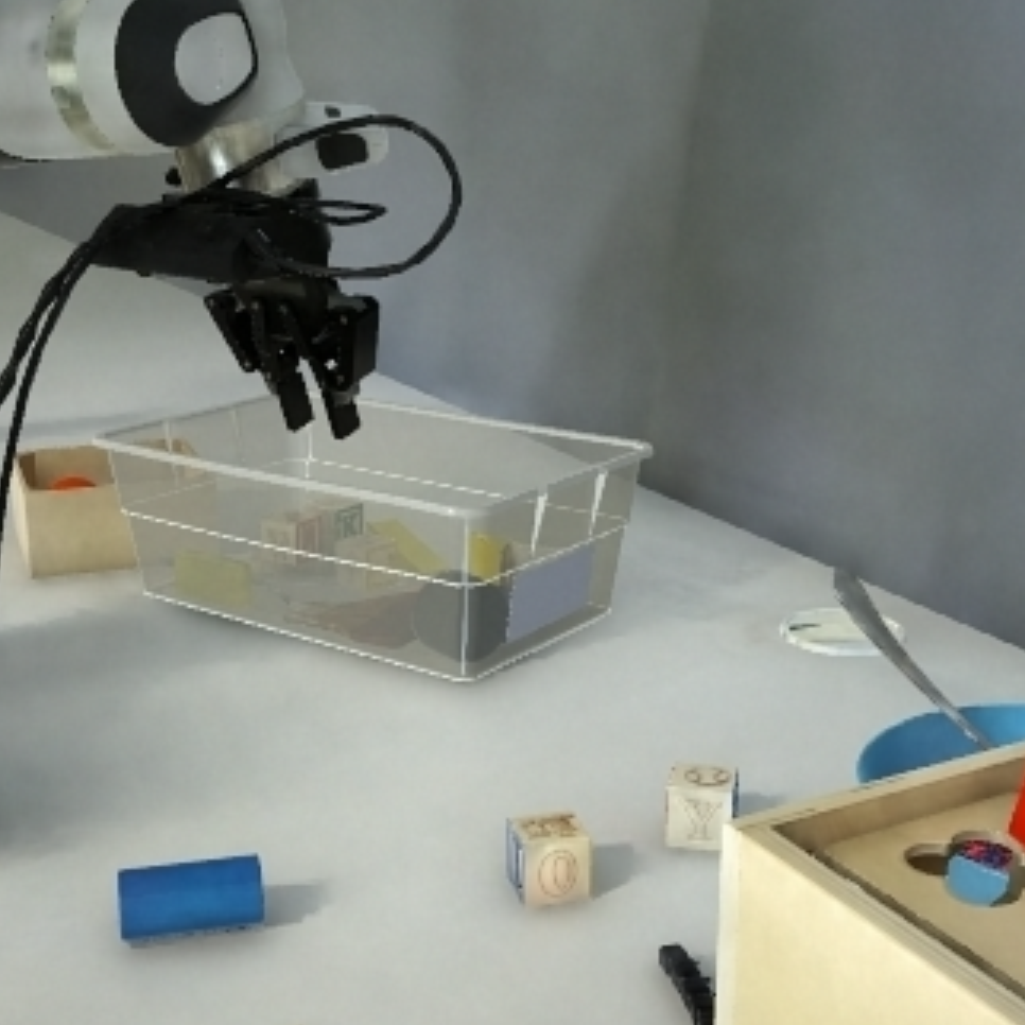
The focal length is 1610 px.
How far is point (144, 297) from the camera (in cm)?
241.7
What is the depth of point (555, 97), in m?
1.431
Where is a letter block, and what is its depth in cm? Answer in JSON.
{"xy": [689, 822], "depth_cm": 74.2}
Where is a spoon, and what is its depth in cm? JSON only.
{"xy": [864, 619], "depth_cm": 74.2}
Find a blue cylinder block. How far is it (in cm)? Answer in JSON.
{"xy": [198, 902], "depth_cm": 65.7}
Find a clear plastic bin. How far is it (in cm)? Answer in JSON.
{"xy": [539, 555], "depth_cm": 96.0}
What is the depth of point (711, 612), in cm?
106.7
